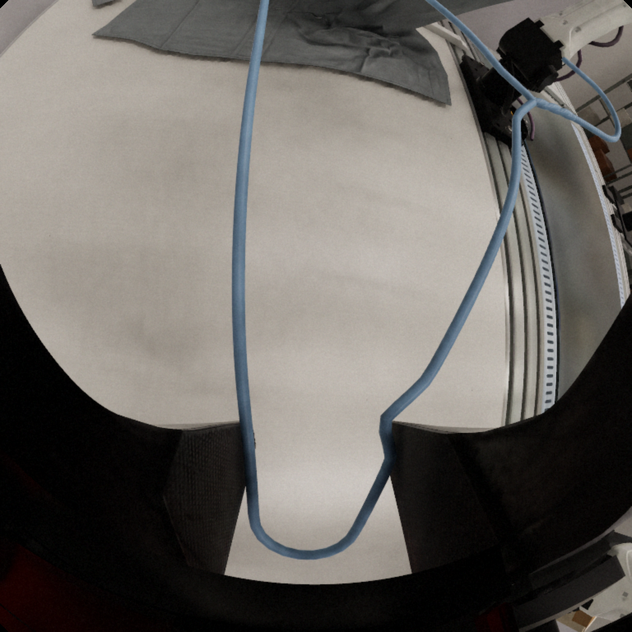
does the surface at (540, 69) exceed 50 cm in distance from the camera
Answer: No.
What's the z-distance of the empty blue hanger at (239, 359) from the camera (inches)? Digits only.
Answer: 3.6
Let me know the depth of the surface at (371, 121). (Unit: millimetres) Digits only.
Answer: 266
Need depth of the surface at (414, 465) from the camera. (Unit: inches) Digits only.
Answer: 3.0
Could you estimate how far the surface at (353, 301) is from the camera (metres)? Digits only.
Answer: 0.231
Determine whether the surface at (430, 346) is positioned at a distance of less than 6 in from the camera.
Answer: No.
